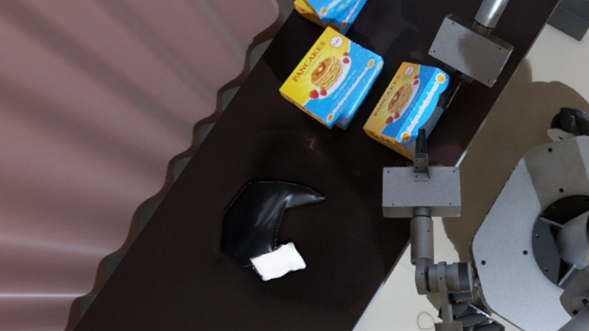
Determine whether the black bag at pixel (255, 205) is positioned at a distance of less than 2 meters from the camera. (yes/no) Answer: Yes.
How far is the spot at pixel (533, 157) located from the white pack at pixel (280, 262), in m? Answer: 0.76 meters.
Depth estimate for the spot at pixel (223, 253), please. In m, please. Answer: 1.53 meters.
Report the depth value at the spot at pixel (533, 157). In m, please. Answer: 1.81 meters.
